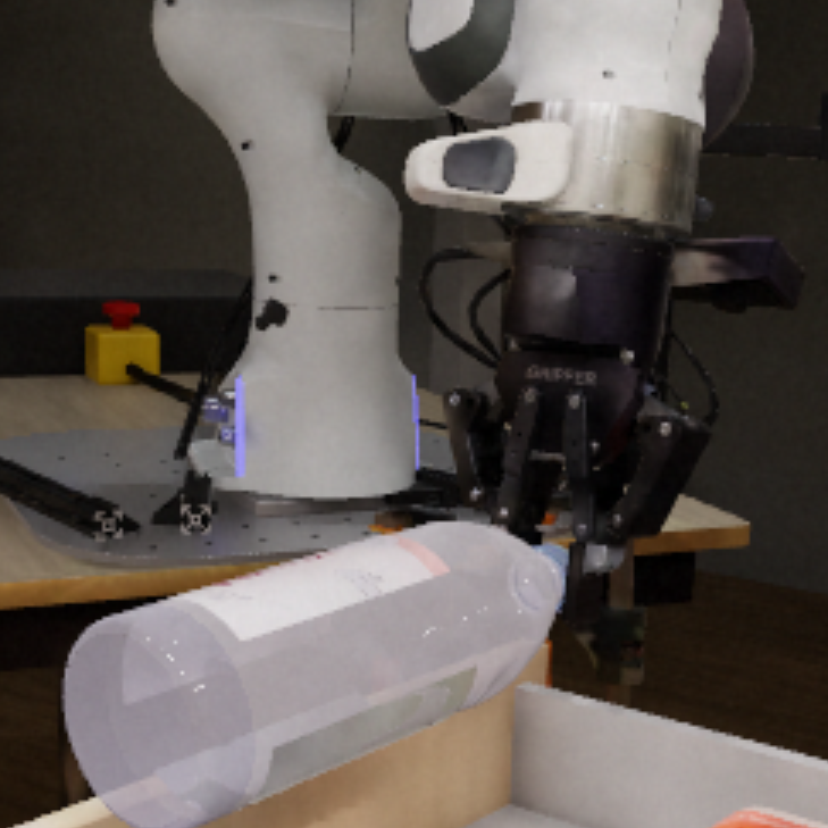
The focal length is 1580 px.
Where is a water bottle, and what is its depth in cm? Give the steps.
Location: (315, 659)
Edge pixels: (283, 563), (350, 762)
Span in pixels = √((350 − 283)² + (762 − 563)²) = 210 px
Actual span ≈ 8.0 cm
Distance from the camera = focal length × actual span / span in pixels = 1580 × 8.0 / 210 = 60.2 cm
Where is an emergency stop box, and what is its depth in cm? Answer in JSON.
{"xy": [107, 359], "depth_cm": 175.7}
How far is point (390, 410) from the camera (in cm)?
121.2
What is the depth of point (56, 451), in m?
1.387
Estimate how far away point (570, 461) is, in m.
0.714
